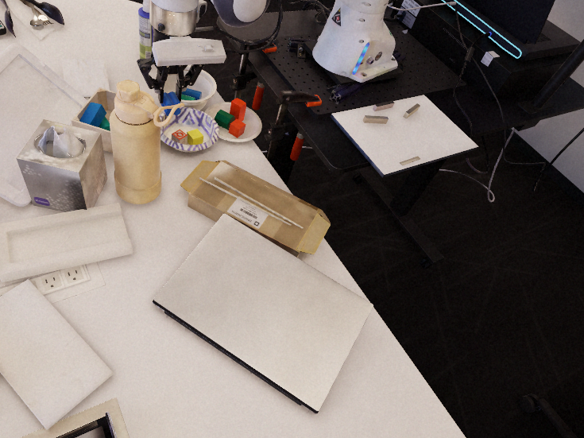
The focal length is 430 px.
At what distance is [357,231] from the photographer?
2017 millimetres

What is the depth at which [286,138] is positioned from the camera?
1.162 meters

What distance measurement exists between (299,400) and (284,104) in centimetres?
60.7

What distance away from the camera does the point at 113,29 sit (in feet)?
4.084

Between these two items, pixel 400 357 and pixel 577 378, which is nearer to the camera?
pixel 400 357

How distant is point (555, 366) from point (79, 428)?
1884 mm

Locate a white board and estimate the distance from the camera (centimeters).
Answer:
(392, 135), 98.7 centimeters

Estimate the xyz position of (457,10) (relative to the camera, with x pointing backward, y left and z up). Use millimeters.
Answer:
(-1277, -468, 593)

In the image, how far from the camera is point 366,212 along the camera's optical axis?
2108mm

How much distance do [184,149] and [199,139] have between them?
6.2cm

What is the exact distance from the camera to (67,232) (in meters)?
0.791

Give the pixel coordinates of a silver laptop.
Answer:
[214,294]

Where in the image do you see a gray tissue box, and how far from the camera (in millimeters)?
[73,163], 746 millimeters

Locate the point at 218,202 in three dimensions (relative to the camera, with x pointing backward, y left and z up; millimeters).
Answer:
(-885, 153, 34)

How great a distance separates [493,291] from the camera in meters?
2.002

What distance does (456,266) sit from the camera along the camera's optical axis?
6.684ft

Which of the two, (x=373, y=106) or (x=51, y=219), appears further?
(x=373, y=106)

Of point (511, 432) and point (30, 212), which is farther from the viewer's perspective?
point (511, 432)

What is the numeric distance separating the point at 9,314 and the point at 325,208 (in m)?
1.531

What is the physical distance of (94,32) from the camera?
3.981ft
